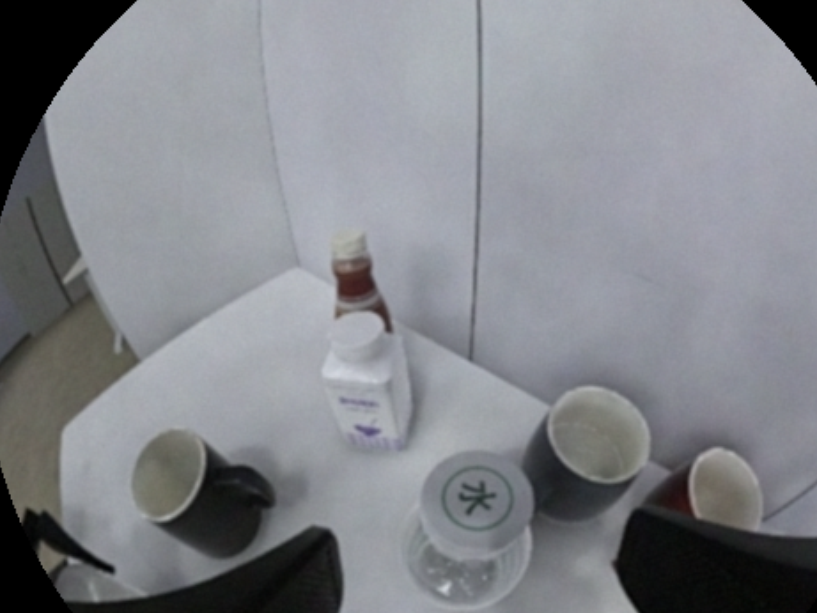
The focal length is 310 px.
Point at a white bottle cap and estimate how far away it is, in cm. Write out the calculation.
Pixel: (362, 341)
Endpoints: (329, 338), (385, 338)
Span in pixels = 385 - 329 = 56 px
Real span: about 3.9 cm
Distance = focal length * real span / span in pixels = 310 * 3.9 / 56 = 21.6 cm
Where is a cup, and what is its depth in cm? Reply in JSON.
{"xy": [220, 519], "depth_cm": 16.4}
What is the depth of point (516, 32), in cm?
13.4
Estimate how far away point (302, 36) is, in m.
0.23
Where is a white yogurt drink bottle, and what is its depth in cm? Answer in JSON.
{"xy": [362, 387], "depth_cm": 21.8}
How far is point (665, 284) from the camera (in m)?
0.17
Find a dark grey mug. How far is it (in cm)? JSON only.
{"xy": [583, 434], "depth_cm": 24.0}
